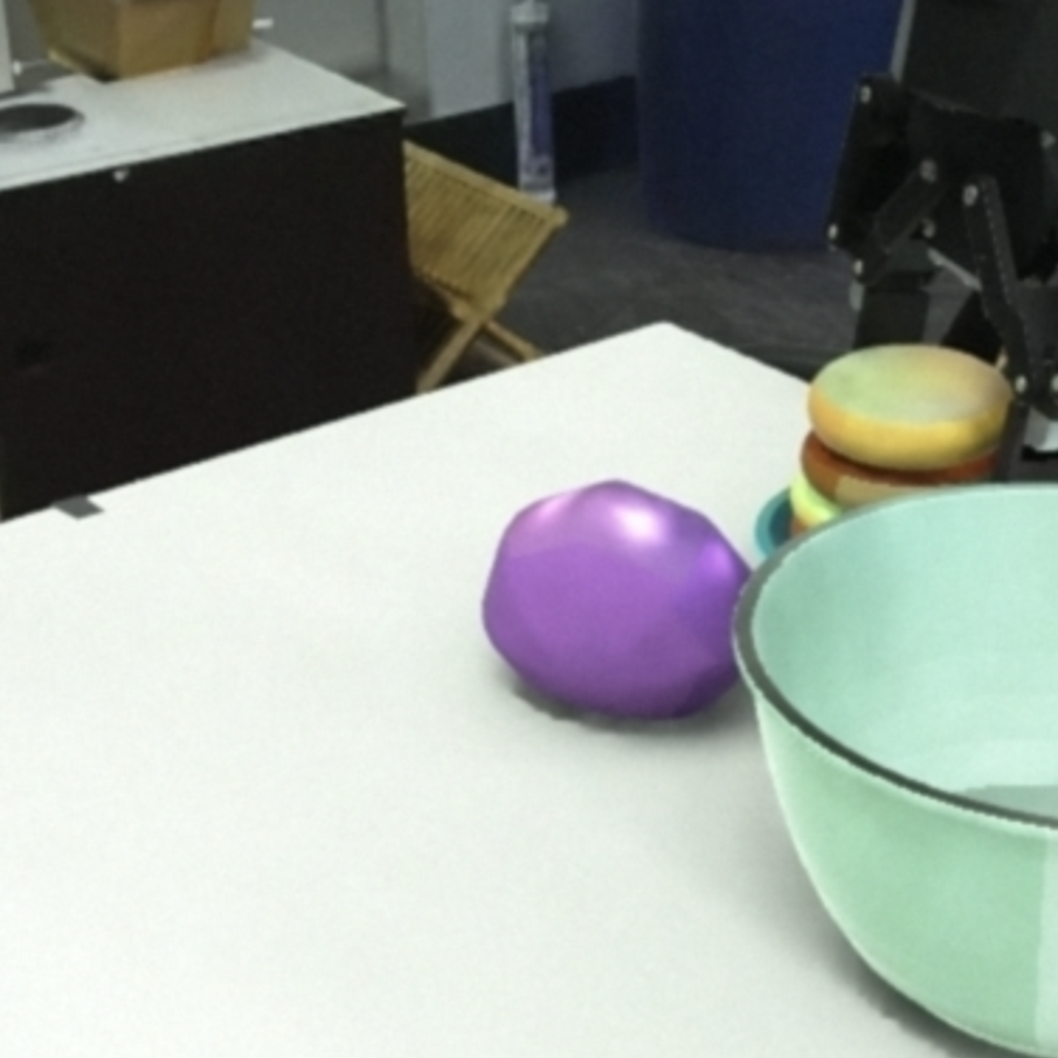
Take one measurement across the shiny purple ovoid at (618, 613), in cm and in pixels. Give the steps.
True size ≈ 6.4 cm
Edges: (587, 708), (658, 495)
Size in pixels = √((658 − 587)² + (708 − 495)²) = 225 px
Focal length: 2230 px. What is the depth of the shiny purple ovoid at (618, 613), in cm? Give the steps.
Distance from the camera = focal length × true size / size in pixels = 2230 × 6.4 / 225 = 63.4 cm
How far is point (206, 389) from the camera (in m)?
2.44
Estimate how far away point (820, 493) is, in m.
0.67
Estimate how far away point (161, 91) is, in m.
2.54
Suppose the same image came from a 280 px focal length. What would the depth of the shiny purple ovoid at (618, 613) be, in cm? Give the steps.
Distance from the camera = focal length × true size / size in pixels = 280 × 6.4 / 225 = 8.0 cm
